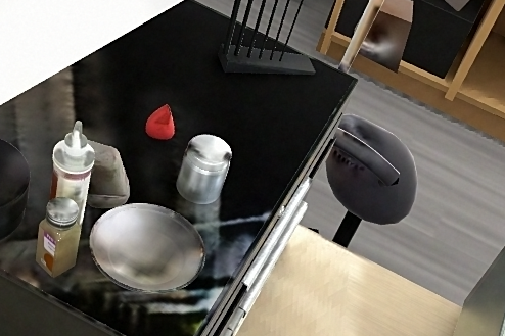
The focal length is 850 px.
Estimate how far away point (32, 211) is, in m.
1.038
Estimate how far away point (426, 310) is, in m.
1.659
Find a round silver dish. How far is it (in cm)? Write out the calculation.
Position in the image: (148, 251)
Edge pixels: (89, 248), (205, 248)
Apparent size = 205 - 89 = 116 px
Real size ~ 13.9 cm
Distance = focal length * real size / apparent size = 850 * 13.9 / 116 = 101.9 cm
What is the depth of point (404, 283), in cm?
169.3
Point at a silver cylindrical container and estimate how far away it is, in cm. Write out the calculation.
Position in the image: (204, 185)
Edge pixels: (192, 202), (214, 136)
Apparent size = sqrt((214 - 192)**2 + (202 - 136)**2) = 70 px
Real size ~ 9.1 cm
Distance = focal length * real size / apparent size = 850 * 9.1 / 70 = 110.5 cm
